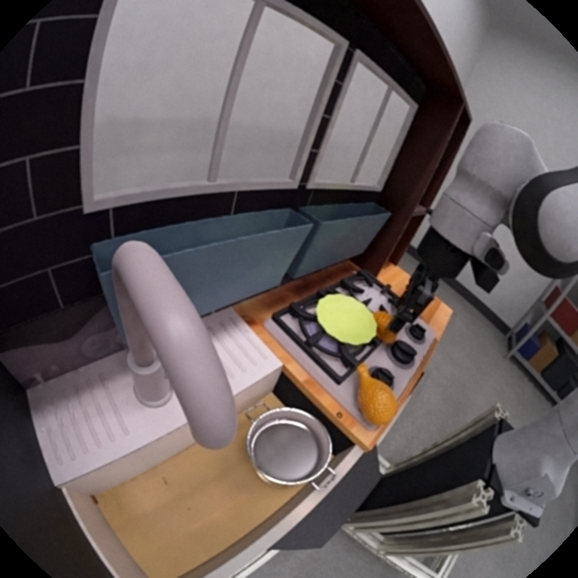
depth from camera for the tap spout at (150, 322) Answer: 9.1 cm.
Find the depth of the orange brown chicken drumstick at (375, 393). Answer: 29.0 cm.
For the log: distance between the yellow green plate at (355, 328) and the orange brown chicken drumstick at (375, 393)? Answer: 12.8 cm.
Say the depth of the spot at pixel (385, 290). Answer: 52.6 cm.
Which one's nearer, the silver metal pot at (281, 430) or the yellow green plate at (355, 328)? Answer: The silver metal pot.
